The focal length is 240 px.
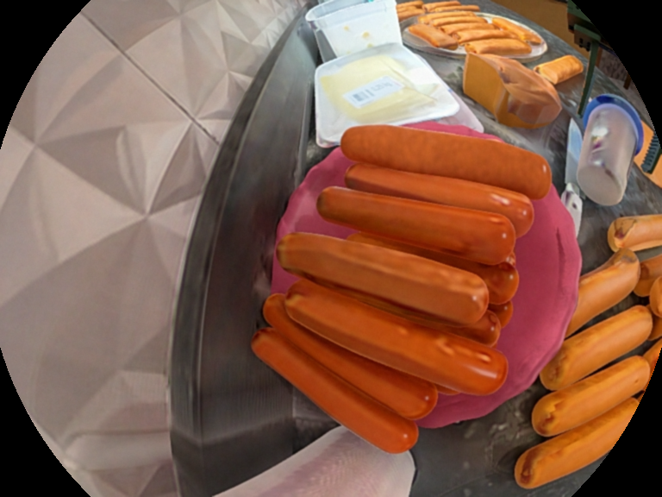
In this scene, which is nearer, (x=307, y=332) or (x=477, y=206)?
(x=477, y=206)

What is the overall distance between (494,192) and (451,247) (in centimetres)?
3.9

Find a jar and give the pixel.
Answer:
(590, 178)

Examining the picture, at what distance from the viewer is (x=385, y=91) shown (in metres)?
0.207

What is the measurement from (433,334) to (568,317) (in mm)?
92

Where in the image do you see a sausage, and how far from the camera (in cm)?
[354,277], 10.6 cm

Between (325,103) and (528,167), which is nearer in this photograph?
(528,167)

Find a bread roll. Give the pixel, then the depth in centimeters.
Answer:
(575, 355), 7.9 centimeters

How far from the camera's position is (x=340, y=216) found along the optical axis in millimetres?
137

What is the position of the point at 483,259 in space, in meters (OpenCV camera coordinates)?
(0.069, 0.005, 0.093)

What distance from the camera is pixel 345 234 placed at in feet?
0.649

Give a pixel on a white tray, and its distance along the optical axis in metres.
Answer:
[364,89], 0.222 metres

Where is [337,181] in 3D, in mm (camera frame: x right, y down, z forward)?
(6, -57, 199)

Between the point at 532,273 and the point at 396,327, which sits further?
the point at 532,273

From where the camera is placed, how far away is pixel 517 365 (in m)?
0.093

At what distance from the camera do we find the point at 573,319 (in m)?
0.085

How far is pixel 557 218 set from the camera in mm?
106

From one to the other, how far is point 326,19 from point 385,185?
0.294 metres

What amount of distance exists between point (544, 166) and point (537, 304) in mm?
85

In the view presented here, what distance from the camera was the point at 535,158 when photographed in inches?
3.41

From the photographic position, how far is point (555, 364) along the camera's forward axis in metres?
0.086
